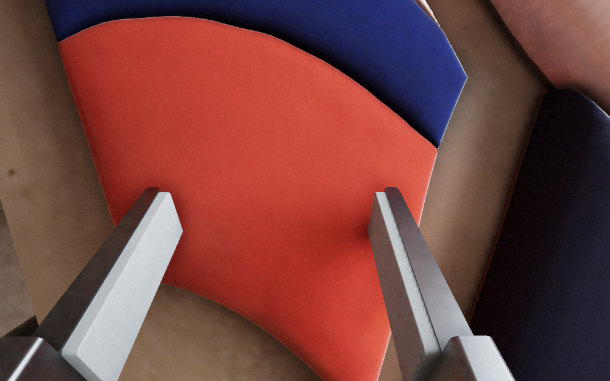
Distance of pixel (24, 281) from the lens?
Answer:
It's 120.5 centimetres away.
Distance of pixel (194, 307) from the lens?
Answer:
It's 13.8 centimetres away.
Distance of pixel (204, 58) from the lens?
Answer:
It's 9.7 centimetres away.
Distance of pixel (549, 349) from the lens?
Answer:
It's 11.3 centimetres away.
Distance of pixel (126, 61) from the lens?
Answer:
It's 9.7 centimetres away.
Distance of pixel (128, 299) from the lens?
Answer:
It's 7.1 centimetres away.
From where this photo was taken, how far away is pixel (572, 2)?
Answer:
I'd estimate 9.7 centimetres.
